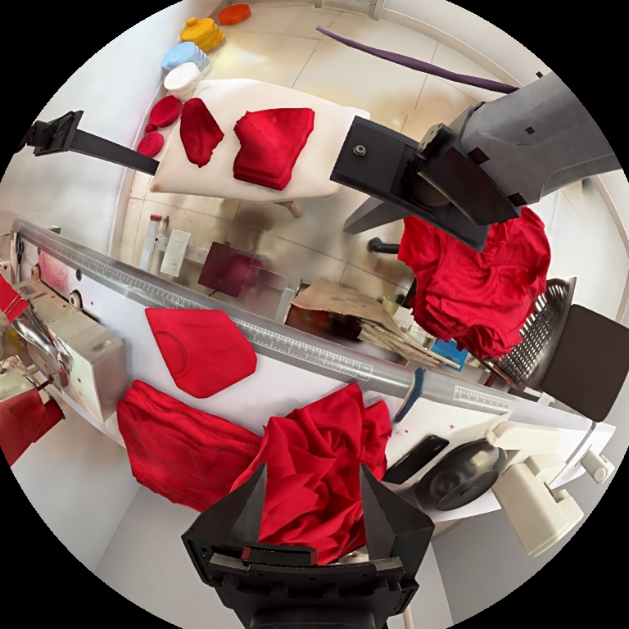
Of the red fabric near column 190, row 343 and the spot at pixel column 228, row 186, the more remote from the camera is the spot at pixel column 228, row 186.
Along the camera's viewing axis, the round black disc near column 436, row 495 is 34.7 cm out.
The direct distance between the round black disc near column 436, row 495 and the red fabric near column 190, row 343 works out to 56.1 cm.
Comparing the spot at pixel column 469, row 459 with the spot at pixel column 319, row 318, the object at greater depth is the spot at pixel column 319, row 318.
